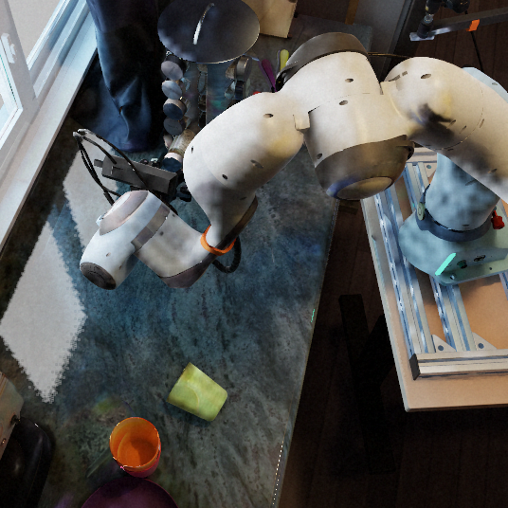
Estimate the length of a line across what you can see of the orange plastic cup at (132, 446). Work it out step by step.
Real size ≈ 7.6 cm
Edges: (117, 461), (153, 426)
Size in the image = √((153 - 117)² + (461 - 426)²) = 50 px
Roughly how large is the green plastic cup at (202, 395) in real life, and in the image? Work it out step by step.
Real size ≈ 8.7 cm
Edges: (176, 381), (221, 406)
Size in the image = √((221 - 176)² + (406 - 381)²) = 51 px
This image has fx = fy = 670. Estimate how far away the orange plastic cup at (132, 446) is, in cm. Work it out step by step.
Distance from the camera = focal length × real size / size in the image = 670 × 7.6 / 50 = 101.8 cm
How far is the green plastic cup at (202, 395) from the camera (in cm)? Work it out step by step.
Distance from the camera = focal length × real size / size in the image = 670 × 8.7 / 51 = 114.3 cm
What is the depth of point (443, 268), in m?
1.241
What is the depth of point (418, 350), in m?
1.205
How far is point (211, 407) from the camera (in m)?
1.121
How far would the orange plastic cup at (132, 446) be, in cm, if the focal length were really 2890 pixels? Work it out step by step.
Distance from the camera = focal length × real size / size in the image = 2890 × 7.6 / 50 = 439.3 cm
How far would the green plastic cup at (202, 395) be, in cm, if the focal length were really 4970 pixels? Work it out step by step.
Distance from the camera = focal length × real size / size in the image = 4970 × 8.7 / 51 = 847.8 cm
